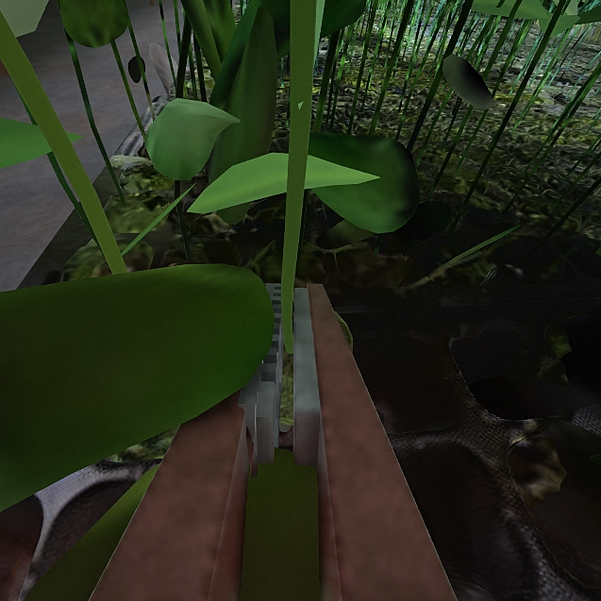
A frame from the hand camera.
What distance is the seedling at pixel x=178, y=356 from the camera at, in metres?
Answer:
Roughly 0.034 m
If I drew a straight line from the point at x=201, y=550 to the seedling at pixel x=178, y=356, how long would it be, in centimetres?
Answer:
Roughly 1.8 cm
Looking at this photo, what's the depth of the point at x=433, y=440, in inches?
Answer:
Roughly 3.9 in
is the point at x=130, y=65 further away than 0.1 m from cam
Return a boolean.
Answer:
True
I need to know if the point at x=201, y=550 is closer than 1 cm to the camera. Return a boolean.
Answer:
False
